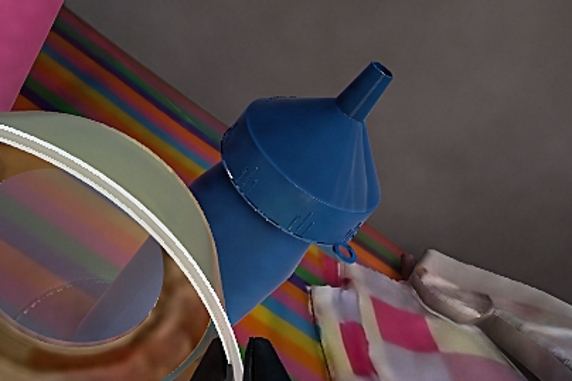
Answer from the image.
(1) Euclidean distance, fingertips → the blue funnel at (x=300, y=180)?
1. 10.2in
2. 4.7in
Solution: 2
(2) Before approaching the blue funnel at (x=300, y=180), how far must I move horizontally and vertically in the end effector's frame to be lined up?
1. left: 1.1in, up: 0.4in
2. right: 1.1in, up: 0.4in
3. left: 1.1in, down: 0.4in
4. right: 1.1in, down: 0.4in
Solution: 4
